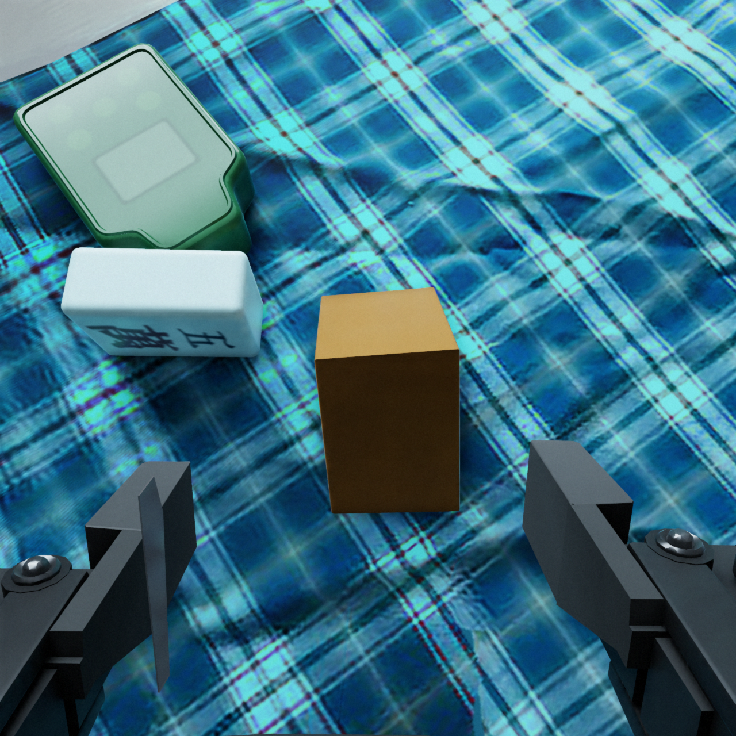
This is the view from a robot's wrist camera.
From the camera, how far is the green case seen at (x=144, y=134) in metres? Answer in a sentence.
Answer:
In this image, the depth of the green case seen at (x=144, y=134) is roughly 0.154 m.
How much larger is the depth of the spot at (x=705, y=92) than that of the spot at (x=184, y=209) in metres? Answer in a sentence.
Answer:
The depth of the spot at (x=705, y=92) exceeds that of the spot at (x=184, y=209) by 0.029 m.
i need the depth for the spot at (x=192, y=347)
Answer in metres. Answer in a sentence.
Answer:
Along the camera's viewing axis, the spot at (x=192, y=347) is 0.144 m out.
Guess how far the spot at (x=72, y=549) is from the lens. Answer in metres. Answer in a sentence.
Answer:
The z-distance from the camera to the spot at (x=72, y=549) is 0.134 m.
how far away is the spot at (x=134, y=176) from the camera in this shot
Answer in metres. Answer in a sentence.
Answer:
The photo places the spot at (x=134, y=176) at a depth of 0.150 m.
Please compute the straight-line distance between the green case seen at (x=144, y=134) and the spot at (x=192, y=347). Answer in metres. Answer in a sentence.
Answer:
The 3D distance between the green case seen at (x=144, y=134) and the spot at (x=192, y=347) comes to 0.057 m.
